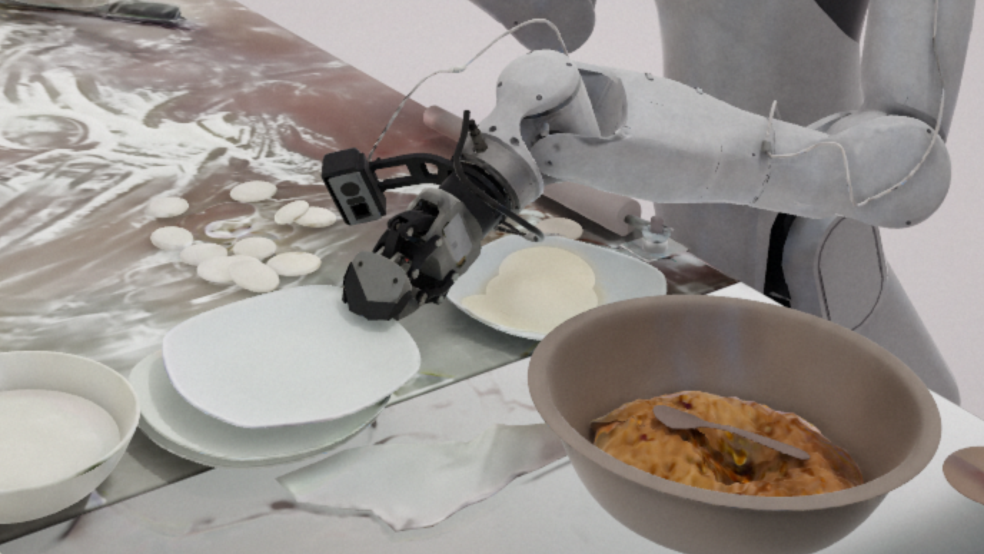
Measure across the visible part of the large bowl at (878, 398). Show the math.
Physical span ~ 27.0 cm
Opposite edges: (530, 396), (929, 463)
Span in the image = sqrt((929 - 530)**2 + (463 - 396)**2) = 405 px
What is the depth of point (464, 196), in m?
1.309
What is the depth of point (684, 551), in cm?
106.9
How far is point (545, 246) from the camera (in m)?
1.482
